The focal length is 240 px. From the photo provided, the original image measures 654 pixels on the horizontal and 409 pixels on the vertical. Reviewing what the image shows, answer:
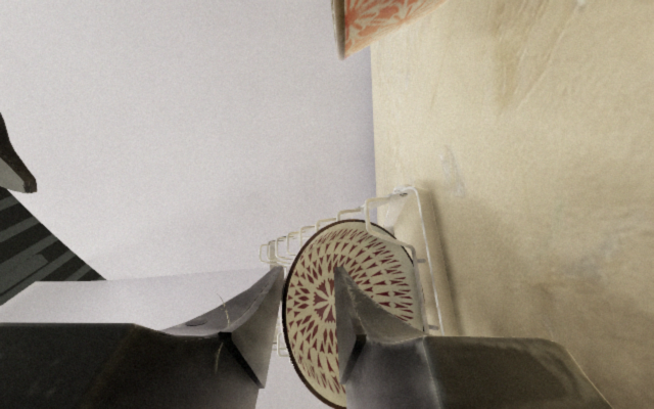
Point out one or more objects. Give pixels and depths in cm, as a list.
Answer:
- white wire dish rack [424, 208]: 16.6 cm

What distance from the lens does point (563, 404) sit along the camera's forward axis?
0.028 meters

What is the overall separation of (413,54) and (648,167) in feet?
0.566

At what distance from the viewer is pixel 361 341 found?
6.6cm

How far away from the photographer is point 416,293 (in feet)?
0.617

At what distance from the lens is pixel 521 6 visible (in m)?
0.074

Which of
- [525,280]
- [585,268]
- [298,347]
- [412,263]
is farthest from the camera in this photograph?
[412,263]

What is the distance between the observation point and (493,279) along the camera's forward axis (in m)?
0.105

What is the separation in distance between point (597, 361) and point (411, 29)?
0.210 meters

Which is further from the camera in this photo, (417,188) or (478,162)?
(417,188)

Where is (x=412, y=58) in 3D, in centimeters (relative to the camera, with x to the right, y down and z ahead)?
(6.6, -11.3, 18.5)

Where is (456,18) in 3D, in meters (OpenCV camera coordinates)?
(0.062, -0.088, 0.113)

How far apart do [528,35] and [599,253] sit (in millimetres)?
65

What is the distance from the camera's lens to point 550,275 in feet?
0.242

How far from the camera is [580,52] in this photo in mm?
57

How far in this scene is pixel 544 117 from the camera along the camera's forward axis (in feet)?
0.229

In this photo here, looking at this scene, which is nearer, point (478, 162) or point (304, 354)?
point (478, 162)
